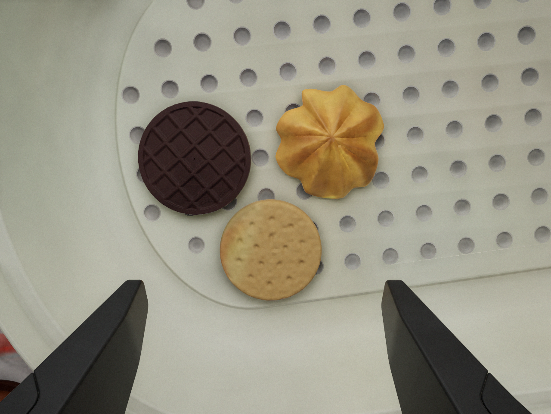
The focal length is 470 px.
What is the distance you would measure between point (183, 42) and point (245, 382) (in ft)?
0.45

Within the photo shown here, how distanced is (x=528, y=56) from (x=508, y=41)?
0.01 metres

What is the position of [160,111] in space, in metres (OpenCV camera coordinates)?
(-0.047, -0.039, 0.191)

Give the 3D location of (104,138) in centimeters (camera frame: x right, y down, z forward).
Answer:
(-7.0, -2.8, 19.4)

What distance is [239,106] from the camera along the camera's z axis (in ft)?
0.62

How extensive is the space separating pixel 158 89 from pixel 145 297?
9.8cm

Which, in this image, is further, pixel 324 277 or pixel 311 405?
pixel 324 277

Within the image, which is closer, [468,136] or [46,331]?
[46,331]

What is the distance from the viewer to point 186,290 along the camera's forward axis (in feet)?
0.66

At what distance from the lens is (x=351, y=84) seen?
0.19 meters

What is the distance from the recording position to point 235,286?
0.20 m

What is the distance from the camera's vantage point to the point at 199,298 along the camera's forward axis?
0.664 feet

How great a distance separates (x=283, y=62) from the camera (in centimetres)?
18.8

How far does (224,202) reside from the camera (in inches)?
7.46

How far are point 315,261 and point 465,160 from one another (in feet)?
0.24

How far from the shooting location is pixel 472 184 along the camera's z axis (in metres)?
0.19

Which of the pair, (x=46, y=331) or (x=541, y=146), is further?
(x=541, y=146)
